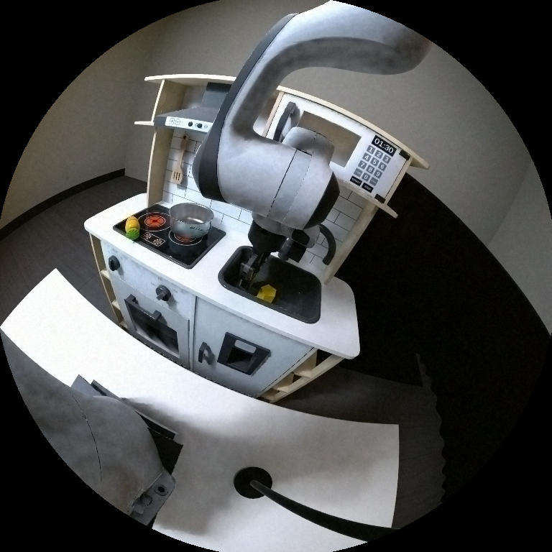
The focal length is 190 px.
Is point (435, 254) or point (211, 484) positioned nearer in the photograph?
point (211, 484)

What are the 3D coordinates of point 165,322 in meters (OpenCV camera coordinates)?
(-0.311, 0.131, 0.477)

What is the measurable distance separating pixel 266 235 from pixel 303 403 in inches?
31.69

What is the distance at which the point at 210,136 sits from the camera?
157 millimetres

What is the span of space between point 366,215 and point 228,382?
704 mm

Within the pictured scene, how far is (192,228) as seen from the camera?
1.379 ft

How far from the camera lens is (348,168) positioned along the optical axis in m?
0.321

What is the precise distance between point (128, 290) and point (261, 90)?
0.562 metres

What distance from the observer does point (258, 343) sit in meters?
0.419

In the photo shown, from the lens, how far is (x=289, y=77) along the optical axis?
100.0 cm

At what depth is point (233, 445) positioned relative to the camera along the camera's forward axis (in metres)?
0.255

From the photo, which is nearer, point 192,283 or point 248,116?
point 248,116

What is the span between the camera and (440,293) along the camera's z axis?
1092 millimetres

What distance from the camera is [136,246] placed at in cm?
36.5

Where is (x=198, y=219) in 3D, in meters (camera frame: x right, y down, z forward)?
(-0.226, -0.163, 0.515)

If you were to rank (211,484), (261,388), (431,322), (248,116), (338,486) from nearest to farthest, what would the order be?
(248,116) < (211,484) < (338,486) < (261,388) < (431,322)

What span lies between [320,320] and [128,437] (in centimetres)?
39.9
